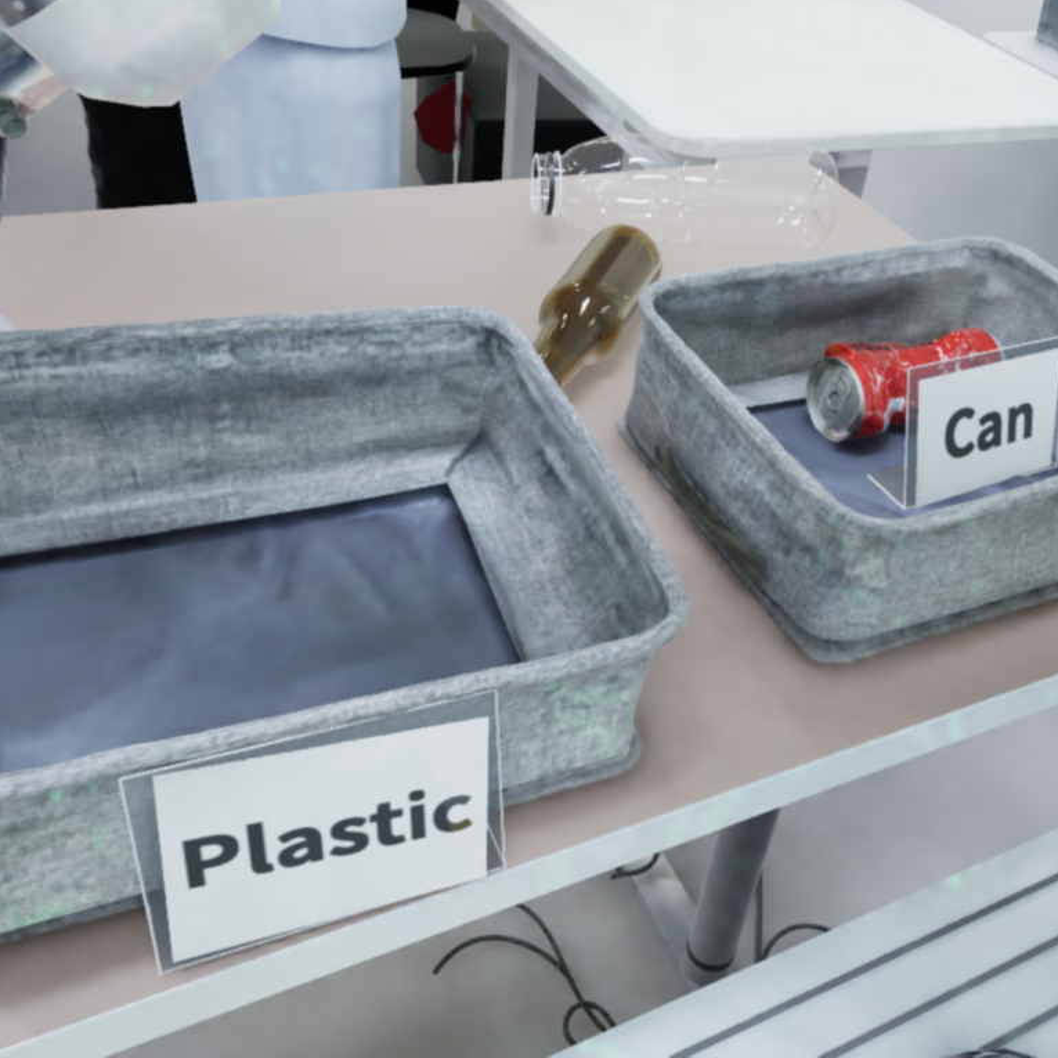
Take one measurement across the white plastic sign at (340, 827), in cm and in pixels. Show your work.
Physical size ≈ 12.1 cm
Edges: (138, 876), (501, 789)
Size in pixels = √((501 - 138)² + (876 - 789)²) = 373 px
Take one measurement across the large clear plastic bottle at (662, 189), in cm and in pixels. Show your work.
Physical size ≈ 22.4 cm
Edges: (531, 181), (838, 200)
Size in pixels = √((838 - 531)² + (200 - 181)²) = 308 px
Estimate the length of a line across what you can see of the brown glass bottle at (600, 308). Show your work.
Physical size ≈ 5.2 cm
Edges: (561, 277), (626, 330)
Size in pixels = √((626 - 561)² + (330 - 277)²) = 84 px
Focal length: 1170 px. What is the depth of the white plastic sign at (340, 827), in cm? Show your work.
Distance = focal length × physical size / size in pixels = 1170 × 12.1 / 373 = 38.0 cm
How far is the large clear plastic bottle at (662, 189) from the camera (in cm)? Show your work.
Distance = focal length × physical size / size in pixels = 1170 × 22.4 / 308 = 85.1 cm
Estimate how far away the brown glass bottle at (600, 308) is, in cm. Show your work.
Distance = focal length × physical size / size in pixels = 1170 × 5.2 / 84 = 72.4 cm
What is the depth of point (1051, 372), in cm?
67.3
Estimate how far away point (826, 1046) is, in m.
0.555
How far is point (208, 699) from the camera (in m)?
0.475
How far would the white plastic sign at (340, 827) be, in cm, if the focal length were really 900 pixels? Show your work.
Distance = focal length × physical size / size in pixels = 900 × 12.1 / 373 = 29.2 cm
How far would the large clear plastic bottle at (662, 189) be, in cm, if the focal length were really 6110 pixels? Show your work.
Distance = focal length × physical size / size in pixels = 6110 × 22.4 / 308 = 444.4 cm
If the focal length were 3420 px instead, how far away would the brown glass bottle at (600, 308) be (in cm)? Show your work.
Distance = focal length × physical size / size in pixels = 3420 × 5.2 / 84 = 211.7 cm
